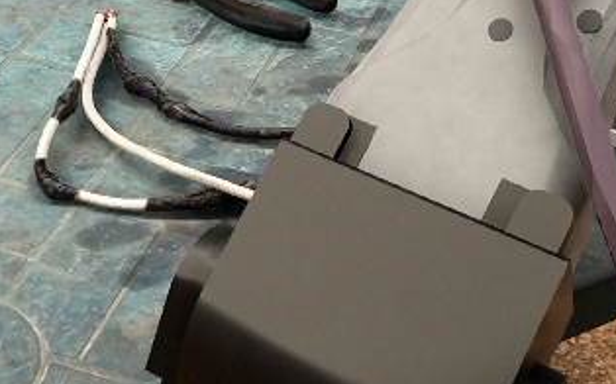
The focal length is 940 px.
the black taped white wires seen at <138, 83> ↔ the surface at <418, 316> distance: 339 mm.
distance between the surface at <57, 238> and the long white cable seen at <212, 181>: 74 mm.
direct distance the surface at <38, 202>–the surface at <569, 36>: 308 mm.
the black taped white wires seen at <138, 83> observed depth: 496 mm.
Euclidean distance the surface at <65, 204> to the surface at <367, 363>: 282 mm.
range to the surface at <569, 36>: 190 mm.
